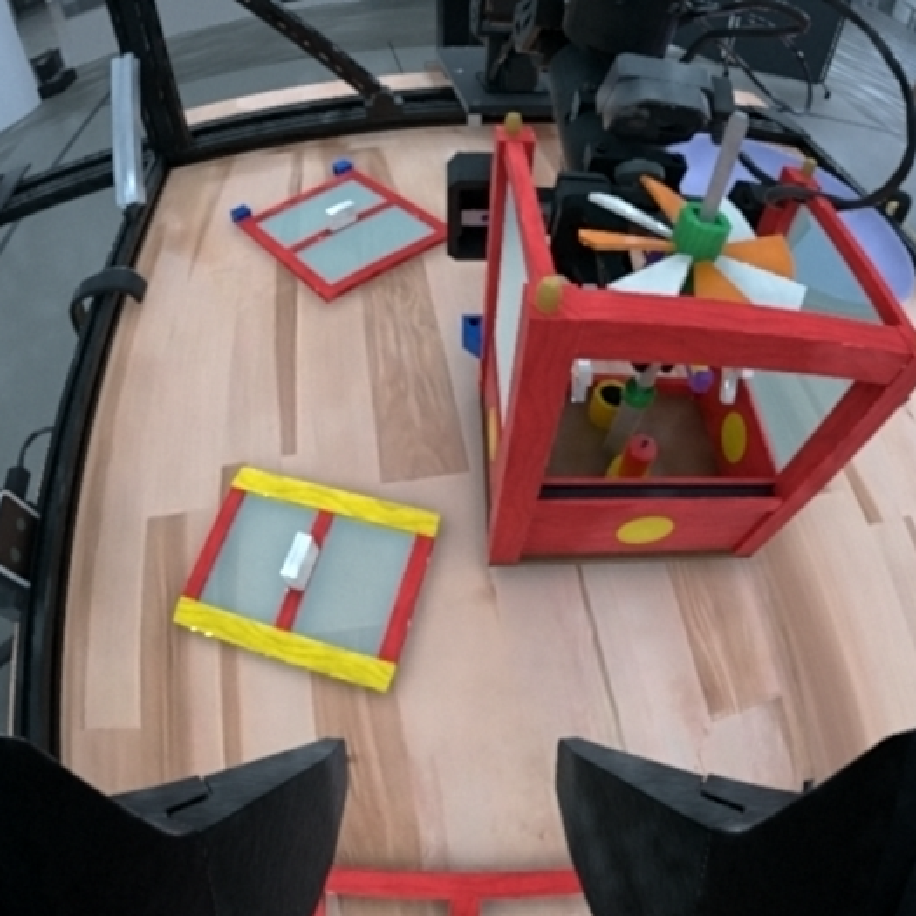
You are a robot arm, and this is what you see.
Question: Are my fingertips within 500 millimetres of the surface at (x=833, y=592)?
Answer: yes

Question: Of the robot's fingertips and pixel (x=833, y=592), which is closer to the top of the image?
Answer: pixel (x=833, y=592)

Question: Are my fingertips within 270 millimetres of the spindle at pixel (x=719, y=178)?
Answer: yes

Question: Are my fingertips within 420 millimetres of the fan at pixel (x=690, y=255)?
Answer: yes

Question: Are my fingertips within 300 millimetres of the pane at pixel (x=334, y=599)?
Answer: yes

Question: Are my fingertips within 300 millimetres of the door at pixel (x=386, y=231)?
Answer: no

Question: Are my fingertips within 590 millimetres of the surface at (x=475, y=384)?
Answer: yes

